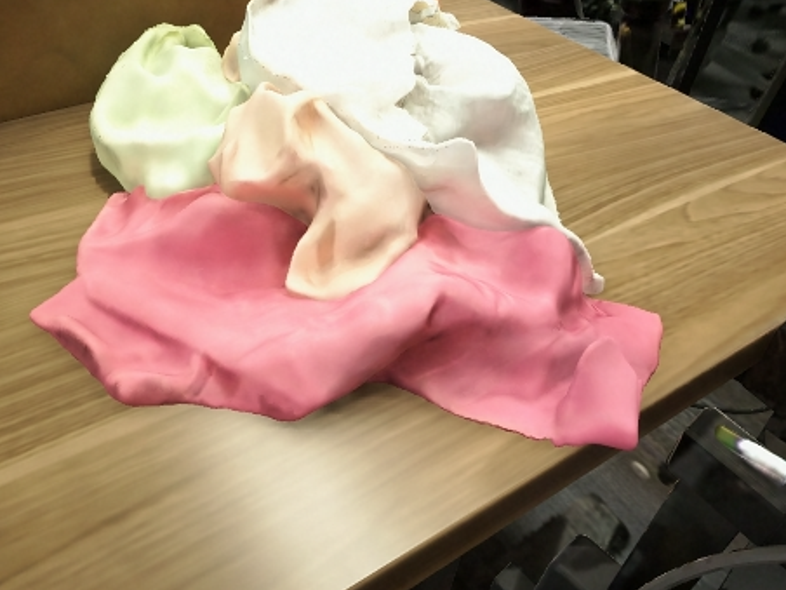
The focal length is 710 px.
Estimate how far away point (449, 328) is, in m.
0.313
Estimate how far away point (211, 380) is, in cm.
31.2
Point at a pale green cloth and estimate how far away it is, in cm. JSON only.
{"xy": [186, 96], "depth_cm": 45.0}
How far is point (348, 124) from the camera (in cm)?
35.3
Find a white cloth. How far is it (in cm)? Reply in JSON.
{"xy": [484, 124], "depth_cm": 39.2}
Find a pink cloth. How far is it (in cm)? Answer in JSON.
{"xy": [519, 361], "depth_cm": 32.8}
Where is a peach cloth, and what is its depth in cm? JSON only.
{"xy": [333, 160], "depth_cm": 33.9}
